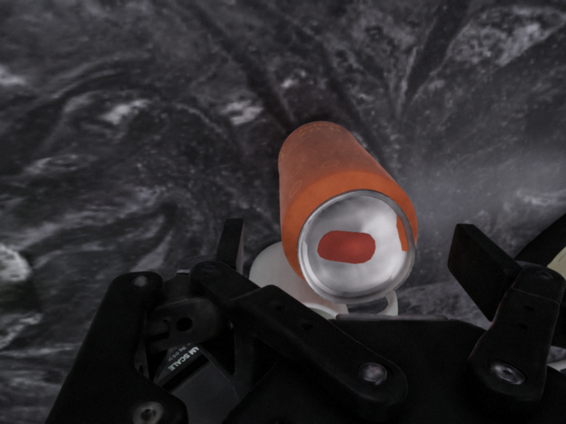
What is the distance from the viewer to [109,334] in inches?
3.31

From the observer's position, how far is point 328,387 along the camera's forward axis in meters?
0.072

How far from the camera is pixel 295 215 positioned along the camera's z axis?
167 millimetres

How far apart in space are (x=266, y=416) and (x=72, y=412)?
3.4cm

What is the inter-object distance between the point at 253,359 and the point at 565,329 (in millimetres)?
95

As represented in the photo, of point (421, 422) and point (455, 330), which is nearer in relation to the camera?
point (421, 422)

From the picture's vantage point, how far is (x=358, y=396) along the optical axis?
6.7 cm

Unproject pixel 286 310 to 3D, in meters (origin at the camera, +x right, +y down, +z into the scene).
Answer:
(0.001, 0.022, 0.086)

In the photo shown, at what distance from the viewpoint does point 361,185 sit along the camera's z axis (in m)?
0.159

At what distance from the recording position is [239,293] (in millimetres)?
98

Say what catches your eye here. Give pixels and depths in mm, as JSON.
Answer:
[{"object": "orange can", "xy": [330, 226], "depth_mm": 159}]

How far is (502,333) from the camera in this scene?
0.269 ft

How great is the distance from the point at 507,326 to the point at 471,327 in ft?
0.037

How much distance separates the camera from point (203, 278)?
0.345 ft

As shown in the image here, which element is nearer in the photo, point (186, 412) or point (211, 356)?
point (186, 412)

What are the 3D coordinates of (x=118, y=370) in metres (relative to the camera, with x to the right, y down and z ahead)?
(-0.032, 0.031, 0.075)

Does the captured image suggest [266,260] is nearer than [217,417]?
Yes

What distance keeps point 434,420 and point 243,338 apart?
44 millimetres
